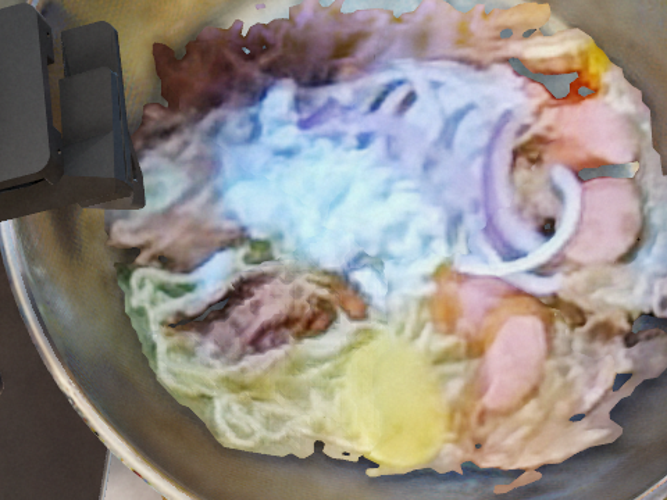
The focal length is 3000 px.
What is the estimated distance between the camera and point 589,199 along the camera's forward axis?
1.308m

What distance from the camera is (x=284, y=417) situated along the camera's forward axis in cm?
127.4

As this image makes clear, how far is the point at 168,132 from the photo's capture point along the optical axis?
1303 mm

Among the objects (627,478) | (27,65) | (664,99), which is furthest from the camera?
(664,99)

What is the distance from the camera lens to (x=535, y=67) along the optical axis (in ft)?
4.342

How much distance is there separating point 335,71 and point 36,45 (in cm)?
29.7

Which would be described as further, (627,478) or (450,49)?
(450,49)

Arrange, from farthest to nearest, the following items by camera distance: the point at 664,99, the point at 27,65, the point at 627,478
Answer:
the point at 664,99 > the point at 627,478 > the point at 27,65

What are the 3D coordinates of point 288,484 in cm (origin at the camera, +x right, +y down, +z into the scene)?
(-1.9, 9.7, 125.1)

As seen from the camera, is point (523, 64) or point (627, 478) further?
point (523, 64)

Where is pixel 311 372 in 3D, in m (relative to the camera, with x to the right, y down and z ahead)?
(-0.009, 0.052, 1.281)

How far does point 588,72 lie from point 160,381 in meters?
0.241

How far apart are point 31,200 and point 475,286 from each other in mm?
306

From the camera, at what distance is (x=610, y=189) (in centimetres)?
131.2

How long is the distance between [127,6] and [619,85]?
21.9cm

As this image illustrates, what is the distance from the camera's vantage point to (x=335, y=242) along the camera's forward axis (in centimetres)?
127.9

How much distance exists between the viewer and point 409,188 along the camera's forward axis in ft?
4.223

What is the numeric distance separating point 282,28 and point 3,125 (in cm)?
31.2

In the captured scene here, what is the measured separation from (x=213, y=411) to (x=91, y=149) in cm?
24.2

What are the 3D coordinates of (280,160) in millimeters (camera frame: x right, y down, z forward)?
(-23, -39, 1291)

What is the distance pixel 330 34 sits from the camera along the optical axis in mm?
1318

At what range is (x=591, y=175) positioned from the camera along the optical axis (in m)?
1.323

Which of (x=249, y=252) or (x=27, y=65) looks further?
(x=249, y=252)
